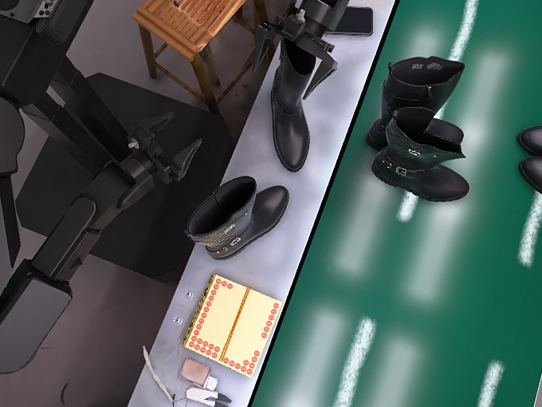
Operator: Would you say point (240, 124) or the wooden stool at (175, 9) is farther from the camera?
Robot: Point (240, 124).
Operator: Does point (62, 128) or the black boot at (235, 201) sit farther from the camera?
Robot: Point (62, 128).
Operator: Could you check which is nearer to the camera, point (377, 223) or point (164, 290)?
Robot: Point (377, 223).
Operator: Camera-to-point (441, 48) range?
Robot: ~1.40 meters.
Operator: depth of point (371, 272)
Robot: ~1.27 meters.
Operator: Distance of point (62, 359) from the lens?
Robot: ~1.94 meters.
